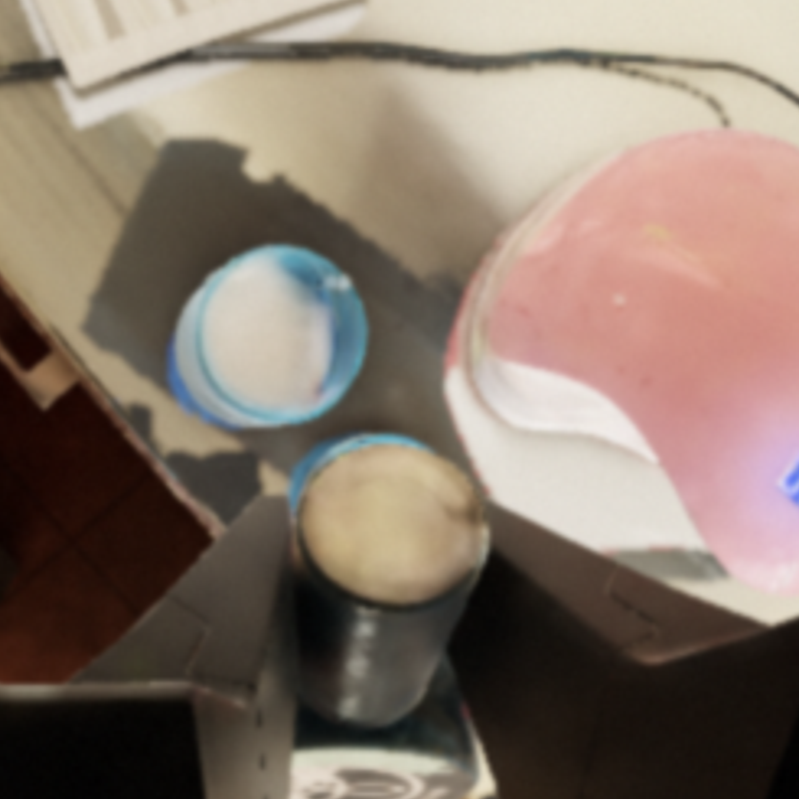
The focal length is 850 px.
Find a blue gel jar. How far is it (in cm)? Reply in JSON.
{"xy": [295, 350], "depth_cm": 26.1}
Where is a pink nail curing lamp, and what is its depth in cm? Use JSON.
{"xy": [784, 363], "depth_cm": 24.5}
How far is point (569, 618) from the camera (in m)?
0.068
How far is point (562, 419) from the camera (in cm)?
32.6
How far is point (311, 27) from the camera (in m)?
0.318
